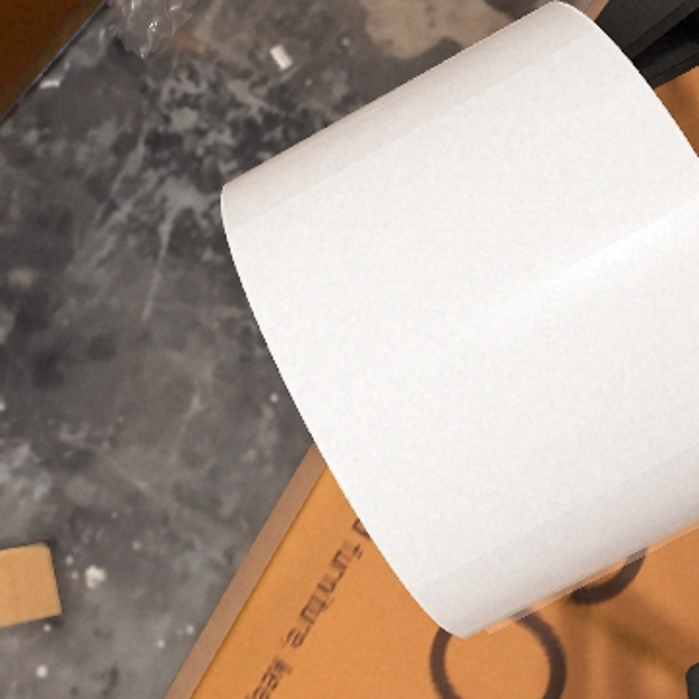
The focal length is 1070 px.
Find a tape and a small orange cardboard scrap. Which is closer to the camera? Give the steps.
Tape: at (533, 364), depth: about 16.7 cm
Small orange cardboard scrap: at (22, 577), depth: about 114.1 cm
Comparison: 16.7 < 114.1
Answer: tape
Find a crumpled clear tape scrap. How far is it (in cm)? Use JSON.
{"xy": [173, 8], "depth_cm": 114.9}
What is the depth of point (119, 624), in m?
1.14
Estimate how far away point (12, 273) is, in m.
1.16
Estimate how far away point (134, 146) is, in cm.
115.3
